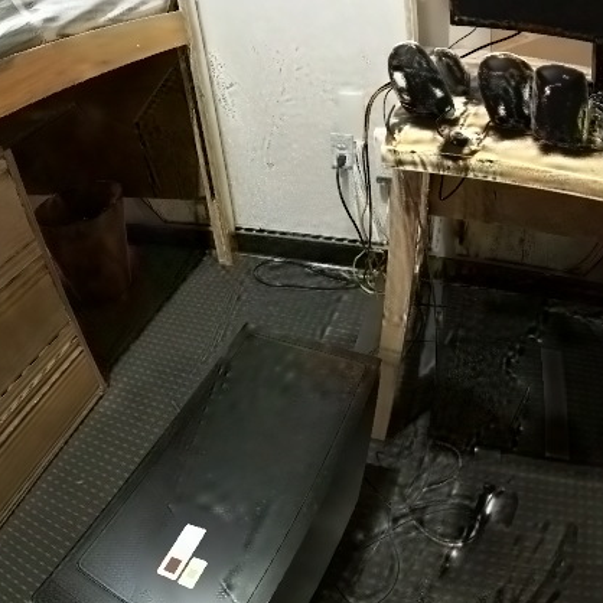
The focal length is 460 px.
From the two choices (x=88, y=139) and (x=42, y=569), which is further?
(x=88, y=139)

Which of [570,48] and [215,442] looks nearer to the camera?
[215,442]

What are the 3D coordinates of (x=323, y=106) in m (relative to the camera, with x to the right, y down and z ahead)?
(0.086, -0.596, 1.315)

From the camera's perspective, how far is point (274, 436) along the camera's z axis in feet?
1.864

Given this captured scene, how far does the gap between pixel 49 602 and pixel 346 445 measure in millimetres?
406

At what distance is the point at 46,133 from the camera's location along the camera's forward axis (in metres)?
1.580

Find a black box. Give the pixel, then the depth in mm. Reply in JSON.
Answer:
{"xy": [270, 501], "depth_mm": 495}

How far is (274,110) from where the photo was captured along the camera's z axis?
1.365m

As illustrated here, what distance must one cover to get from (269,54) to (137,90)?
1.557 ft

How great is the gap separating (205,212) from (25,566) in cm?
135.3

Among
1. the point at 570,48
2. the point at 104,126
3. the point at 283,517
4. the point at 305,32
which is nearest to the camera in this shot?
the point at 283,517

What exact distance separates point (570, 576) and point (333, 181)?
1309mm

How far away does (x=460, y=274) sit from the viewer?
5.047 ft

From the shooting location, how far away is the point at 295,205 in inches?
61.86

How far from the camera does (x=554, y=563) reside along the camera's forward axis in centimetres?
79.0

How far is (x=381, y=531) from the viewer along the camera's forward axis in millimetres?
896

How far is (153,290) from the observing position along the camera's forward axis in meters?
1.602

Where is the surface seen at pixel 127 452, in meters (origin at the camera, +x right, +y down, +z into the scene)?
(-0.434, 0.391, 1.059)
